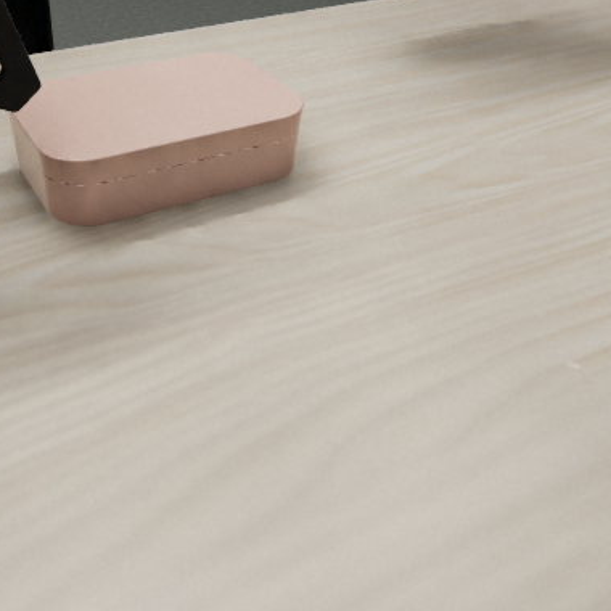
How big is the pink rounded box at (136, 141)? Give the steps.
Actual span ≈ 12.9 cm
Endpoints: (17, 162), (302, 113)
Span in pixels = √((302 − 17)² + (162 − 113)²) = 289 px
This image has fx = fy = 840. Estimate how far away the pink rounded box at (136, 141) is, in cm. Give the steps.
Depth = focal length × actual span ÷ span in pixels = 840 × 12.9 ÷ 289 = 37.5 cm
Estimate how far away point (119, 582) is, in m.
0.21
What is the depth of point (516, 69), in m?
0.52
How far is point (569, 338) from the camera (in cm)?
30.1
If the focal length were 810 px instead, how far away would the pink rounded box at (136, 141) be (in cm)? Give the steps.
Depth = focal length × actual span ÷ span in pixels = 810 × 12.9 ÷ 289 = 36.2 cm
